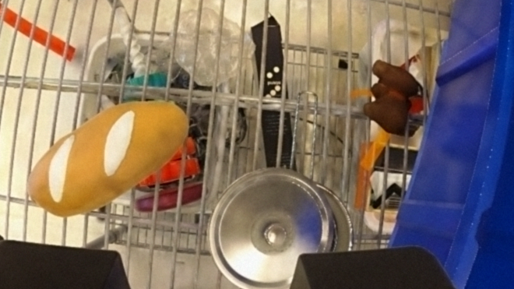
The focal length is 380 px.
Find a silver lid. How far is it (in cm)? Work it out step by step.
Location: (272, 202)
Opposite edges: (221, 273), (315, 183)
Size in pixels = sqrt((315 - 221)^2 + (273 - 183)^2) = 130 px
Physical size ≈ 9.8 cm
Depth = focal length * physical size / size in pixels = 380 * 9.8 / 130 = 28.6 cm
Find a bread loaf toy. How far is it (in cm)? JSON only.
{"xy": [77, 177], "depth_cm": 26.2}
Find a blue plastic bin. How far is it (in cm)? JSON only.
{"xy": [500, 64], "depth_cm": 19.7}
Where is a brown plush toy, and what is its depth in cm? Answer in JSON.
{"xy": [385, 93], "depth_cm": 30.5}
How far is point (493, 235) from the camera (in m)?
0.286
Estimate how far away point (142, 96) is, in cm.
32.6
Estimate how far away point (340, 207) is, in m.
0.288
